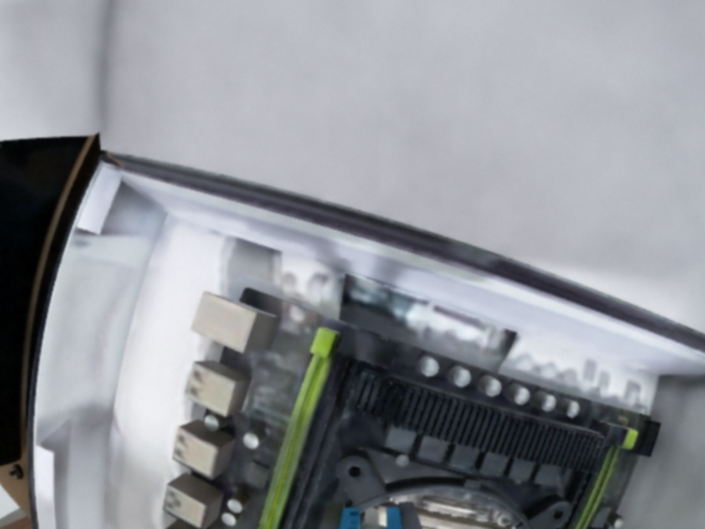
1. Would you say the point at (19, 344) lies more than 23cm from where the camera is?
no
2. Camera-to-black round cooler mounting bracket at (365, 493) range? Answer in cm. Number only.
10
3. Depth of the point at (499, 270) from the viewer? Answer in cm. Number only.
9
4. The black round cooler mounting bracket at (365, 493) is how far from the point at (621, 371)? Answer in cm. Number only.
12
